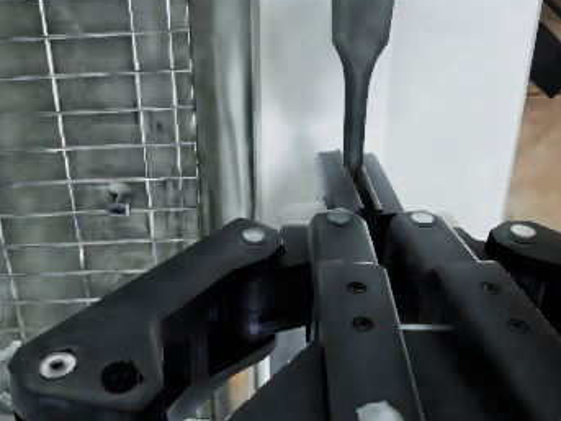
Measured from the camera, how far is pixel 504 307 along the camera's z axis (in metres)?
0.096

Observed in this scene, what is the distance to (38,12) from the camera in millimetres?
396

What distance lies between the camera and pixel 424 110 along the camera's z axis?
0.675ft

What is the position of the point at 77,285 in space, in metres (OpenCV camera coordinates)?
(-0.175, 0.065, 0.509)

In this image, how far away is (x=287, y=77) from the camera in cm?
19.5

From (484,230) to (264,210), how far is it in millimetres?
82

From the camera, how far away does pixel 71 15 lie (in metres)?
0.399

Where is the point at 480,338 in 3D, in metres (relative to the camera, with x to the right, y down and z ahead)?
(0.028, 0.018, 0.091)

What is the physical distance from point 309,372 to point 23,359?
0.042 meters

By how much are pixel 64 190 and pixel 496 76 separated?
1.175 ft

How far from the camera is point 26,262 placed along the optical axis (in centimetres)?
49.6

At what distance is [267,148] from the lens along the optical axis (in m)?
0.206

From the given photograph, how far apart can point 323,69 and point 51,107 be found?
300 mm

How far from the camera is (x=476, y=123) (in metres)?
0.210

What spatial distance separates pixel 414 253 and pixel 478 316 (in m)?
0.025

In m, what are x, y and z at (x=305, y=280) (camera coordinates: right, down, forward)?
(0.005, 0.014, 0.123)

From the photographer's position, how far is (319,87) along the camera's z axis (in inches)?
7.80
